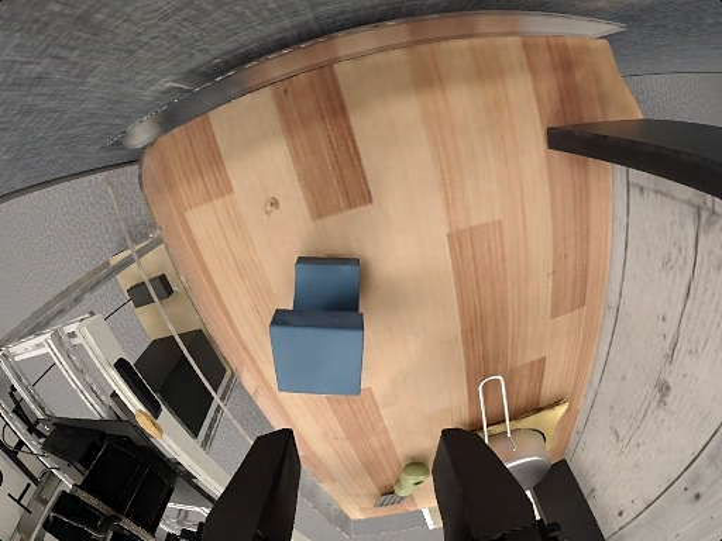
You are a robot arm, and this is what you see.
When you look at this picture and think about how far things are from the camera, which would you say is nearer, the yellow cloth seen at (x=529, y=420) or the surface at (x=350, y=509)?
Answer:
yellow cloth seen at (x=529, y=420)
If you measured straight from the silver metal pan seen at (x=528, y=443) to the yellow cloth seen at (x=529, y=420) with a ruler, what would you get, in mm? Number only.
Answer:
18
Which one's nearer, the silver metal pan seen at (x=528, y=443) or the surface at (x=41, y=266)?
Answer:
silver metal pan seen at (x=528, y=443)
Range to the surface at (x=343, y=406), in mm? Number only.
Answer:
192
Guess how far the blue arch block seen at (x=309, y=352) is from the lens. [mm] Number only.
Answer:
97
